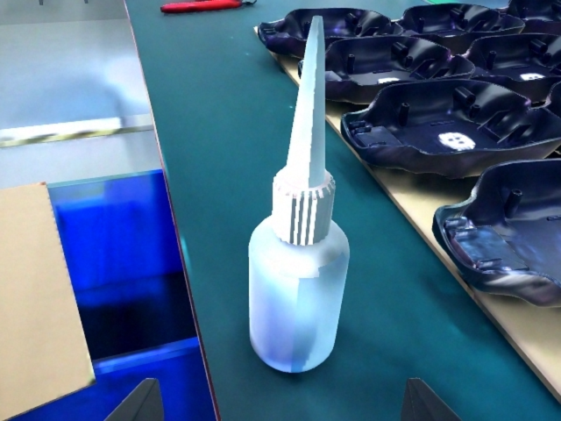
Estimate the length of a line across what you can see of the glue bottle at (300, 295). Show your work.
Physical size ≈ 3.1 cm
Edges: (249, 291), (341, 299)
Size in pixels = √((341 − 249)² + (299 − 291)²) = 92 px
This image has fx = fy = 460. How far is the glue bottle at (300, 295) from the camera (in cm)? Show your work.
Distance = focal length × physical size ÷ size in pixels = 460 × 3.1 ÷ 92 = 15.5 cm
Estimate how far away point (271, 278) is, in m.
0.14
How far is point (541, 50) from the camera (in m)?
0.40
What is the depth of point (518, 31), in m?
0.42
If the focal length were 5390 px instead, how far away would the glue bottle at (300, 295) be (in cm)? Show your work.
Distance = focal length × physical size ÷ size in pixels = 5390 × 3.1 ÷ 92 = 181.6 cm
